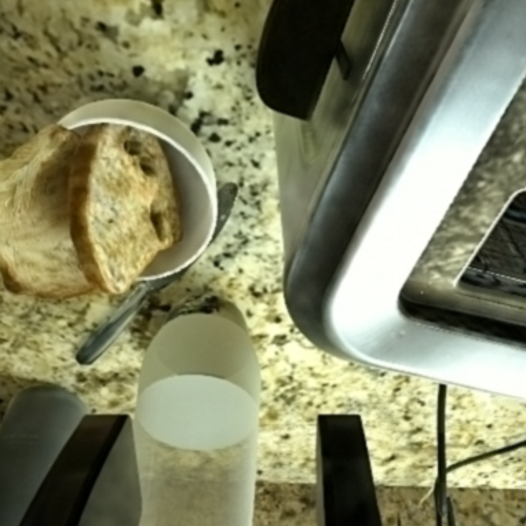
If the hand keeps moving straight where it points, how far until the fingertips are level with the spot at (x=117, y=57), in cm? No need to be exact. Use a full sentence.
In the gripper's forward direction, the gap from the tips to the spot at (x=117, y=57) measures 27 cm.

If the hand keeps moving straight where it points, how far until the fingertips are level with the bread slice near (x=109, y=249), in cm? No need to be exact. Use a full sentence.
In the gripper's forward direction, the gap from the tips to the bread slice near (x=109, y=249) measures 20 cm.

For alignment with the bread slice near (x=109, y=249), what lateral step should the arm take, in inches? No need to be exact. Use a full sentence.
The lateral move that lines the hand up with the bread slice near (x=109, y=249) is 3 in left.

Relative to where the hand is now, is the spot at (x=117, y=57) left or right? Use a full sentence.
To grasp the spot at (x=117, y=57), the jaws have to slide left.

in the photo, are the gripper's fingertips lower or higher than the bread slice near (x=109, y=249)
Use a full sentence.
In the photo, the gripper's fingertips appear lower than the bread slice near (x=109, y=249).

